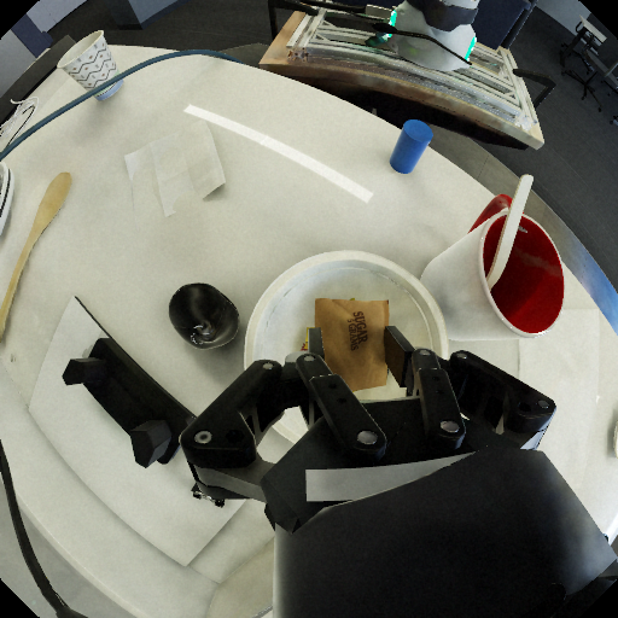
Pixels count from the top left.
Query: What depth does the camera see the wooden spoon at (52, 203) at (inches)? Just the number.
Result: 10.8
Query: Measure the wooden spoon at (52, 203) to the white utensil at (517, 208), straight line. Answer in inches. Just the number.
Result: 21.3
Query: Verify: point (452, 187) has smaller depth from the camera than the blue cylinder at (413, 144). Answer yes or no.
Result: No.
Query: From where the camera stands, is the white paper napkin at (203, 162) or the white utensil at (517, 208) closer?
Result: white utensil
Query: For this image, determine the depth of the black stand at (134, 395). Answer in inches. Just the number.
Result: 9.0
